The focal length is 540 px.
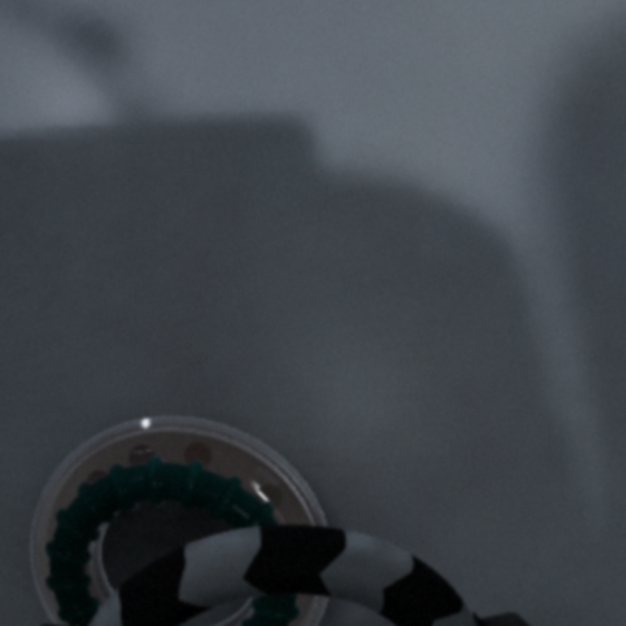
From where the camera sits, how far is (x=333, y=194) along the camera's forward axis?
0.522 ft

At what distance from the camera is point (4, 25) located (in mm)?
155

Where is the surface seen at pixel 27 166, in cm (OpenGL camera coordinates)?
(-9.0, 4.7, -15.1)

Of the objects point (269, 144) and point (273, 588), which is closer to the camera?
point (273, 588)

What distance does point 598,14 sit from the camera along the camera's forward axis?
0.583 ft

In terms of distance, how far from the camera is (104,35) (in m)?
0.158

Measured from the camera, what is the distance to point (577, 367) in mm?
161

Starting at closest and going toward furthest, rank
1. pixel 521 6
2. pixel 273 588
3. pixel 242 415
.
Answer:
pixel 273 588 < pixel 242 415 < pixel 521 6

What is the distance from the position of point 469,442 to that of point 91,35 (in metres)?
0.181

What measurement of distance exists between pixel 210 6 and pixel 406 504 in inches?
6.79

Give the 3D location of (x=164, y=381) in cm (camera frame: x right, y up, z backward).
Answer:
(-4.2, -2.0, -14.9)

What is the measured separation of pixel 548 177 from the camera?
6.56 inches

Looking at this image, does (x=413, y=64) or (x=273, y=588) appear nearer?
(x=273, y=588)

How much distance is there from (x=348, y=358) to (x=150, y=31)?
125 millimetres

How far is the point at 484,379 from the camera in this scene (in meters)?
0.158

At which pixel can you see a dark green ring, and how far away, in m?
(225,496), 0.115 m

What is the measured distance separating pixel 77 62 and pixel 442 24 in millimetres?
127

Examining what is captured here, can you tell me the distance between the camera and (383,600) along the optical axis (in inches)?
2.43
